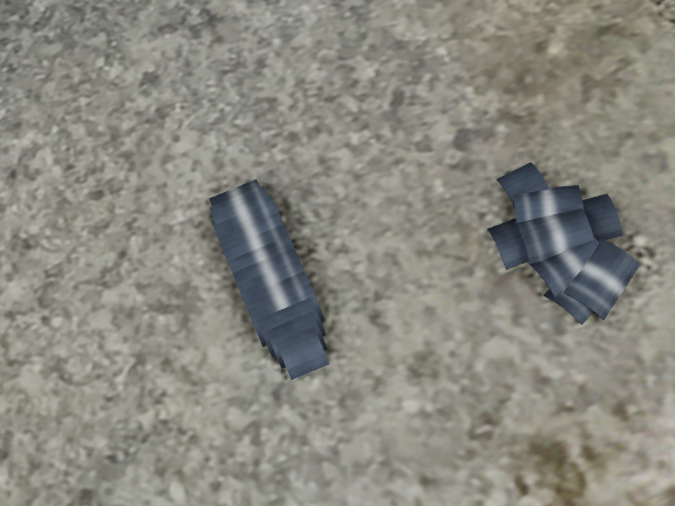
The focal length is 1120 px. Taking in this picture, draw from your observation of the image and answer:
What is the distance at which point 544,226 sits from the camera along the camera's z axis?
394 mm

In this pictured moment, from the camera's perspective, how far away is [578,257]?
39.1 cm

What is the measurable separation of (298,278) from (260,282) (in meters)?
0.013

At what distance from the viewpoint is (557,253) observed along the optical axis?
393 millimetres

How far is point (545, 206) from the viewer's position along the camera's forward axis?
1.306 feet

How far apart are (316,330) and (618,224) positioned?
0.113 meters

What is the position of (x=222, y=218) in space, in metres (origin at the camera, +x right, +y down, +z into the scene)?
(-0.042, -0.012, 0.402)

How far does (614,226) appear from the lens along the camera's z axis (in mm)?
397

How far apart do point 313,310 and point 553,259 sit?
8.6 centimetres

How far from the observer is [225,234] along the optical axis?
40.0cm

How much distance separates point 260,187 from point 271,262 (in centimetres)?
3.0

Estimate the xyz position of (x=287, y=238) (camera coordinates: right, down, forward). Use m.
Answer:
(-0.018, -0.005, 0.398)

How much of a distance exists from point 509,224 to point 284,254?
8.1cm

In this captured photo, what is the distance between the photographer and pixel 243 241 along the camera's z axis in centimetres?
39.9

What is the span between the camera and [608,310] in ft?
1.271

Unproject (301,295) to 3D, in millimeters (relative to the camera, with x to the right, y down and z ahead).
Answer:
(-12, 15, 391)

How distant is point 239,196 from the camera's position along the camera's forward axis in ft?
1.332

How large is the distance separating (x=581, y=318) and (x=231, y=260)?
4.87 inches
